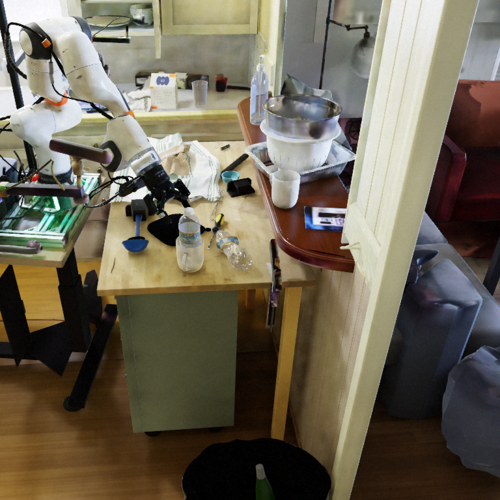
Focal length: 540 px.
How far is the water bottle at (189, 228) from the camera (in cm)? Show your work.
Actual size ≈ 9.6 cm
Edge pixels: (189, 216), (189, 247)
Size in pixels = 247 - 216 = 31 px
Depth = focal length · actual size / size in pixels = 540 · 9.6 / 31 = 167.2 cm
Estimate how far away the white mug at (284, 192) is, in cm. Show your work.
Actual size ≈ 12.2 cm
Edge pixels: (284, 170), (284, 208)
Size in pixels = 208 - 170 = 38 px
Depth = focal length · actual size / size in pixels = 540 · 12.2 / 38 = 173.4 cm
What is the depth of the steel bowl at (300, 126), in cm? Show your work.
Actual size ≈ 23.1 cm
Edge pixels: (265, 117), (338, 117)
Size in pixels = 338 - 265 = 73 px
Depth = focal length · actual size / size in pixels = 540 · 23.1 / 73 = 170.9 cm
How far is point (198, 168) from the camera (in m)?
2.240
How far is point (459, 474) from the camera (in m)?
2.123
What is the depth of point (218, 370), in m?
1.992
